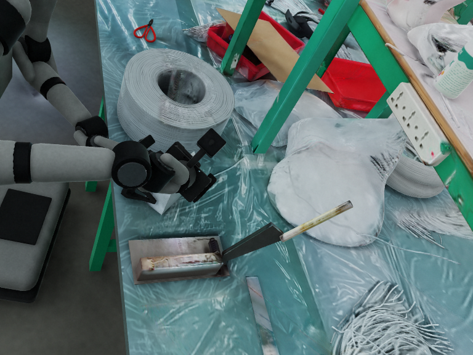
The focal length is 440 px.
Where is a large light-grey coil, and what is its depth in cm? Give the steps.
Location: (221, 100)
Edge pixels: (125, 69), (228, 120)
Span in the image = sqrt((228 - 125)^2 + (120 - 69)^2) = 115 px
True span: about 30.4 cm
Distance from the camera = focal length * true span / span in the image = 440 * 30.4 / 115 = 116.3 cm
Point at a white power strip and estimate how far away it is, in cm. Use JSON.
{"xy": [406, 105], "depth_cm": 81.6}
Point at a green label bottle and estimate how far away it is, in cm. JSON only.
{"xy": [463, 70], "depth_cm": 76.6}
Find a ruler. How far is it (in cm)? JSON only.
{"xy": [258, 304], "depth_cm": 101.7}
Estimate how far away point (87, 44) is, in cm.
251.4
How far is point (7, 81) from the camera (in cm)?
112.2
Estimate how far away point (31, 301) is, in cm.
147.6
